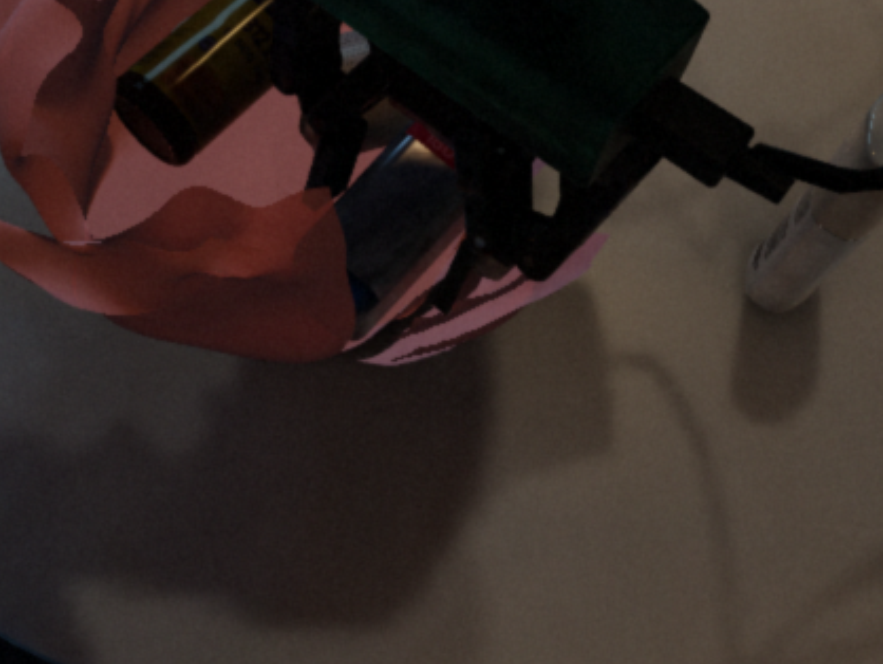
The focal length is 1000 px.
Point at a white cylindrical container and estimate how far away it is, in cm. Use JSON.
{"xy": [793, 252], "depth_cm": 39.2}
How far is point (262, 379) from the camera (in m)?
0.416
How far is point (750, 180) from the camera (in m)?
0.189
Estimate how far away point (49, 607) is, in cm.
37.3
